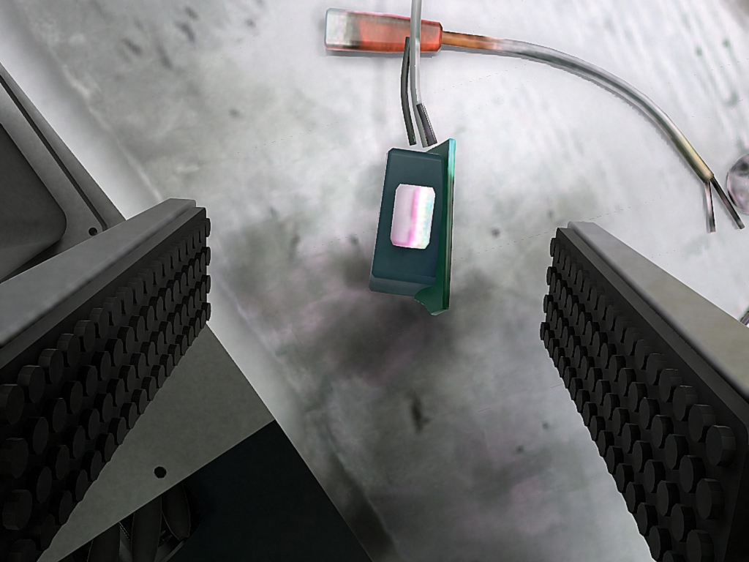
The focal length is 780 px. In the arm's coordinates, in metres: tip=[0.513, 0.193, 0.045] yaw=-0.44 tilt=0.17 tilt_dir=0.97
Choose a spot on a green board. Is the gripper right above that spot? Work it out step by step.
Green board: pixel (425, 239)
Where the gripper would land: (376, 257)
Gap right in the picture ≈ 0.009 m
Gap up in the picture ≈ 0.005 m
Picture right, in the arm's axes = (cos(yaw), sin(yaw)) = (cos(-0.44), sin(-0.44)) = (0.905, -0.426)
Picture up, in the arm's axes = (-sin(yaw), cos(yaw)) = (0.426, 0.905)
Move = gap right × picture right + gap up × picture up = 0.009 × (0.905, -0.426) + 0.005 × (0.426, 0.905) = (0.010, 0.001) m
Target = tip + move = (0.513, 0.193) + (0.010, 0.001) = (0.523, 0.194) m
Distance to move = √(0.010² + 0.001²) = 0.010 m
Lined up (within 0.02 m)? 0.010 < 0.02, so yes
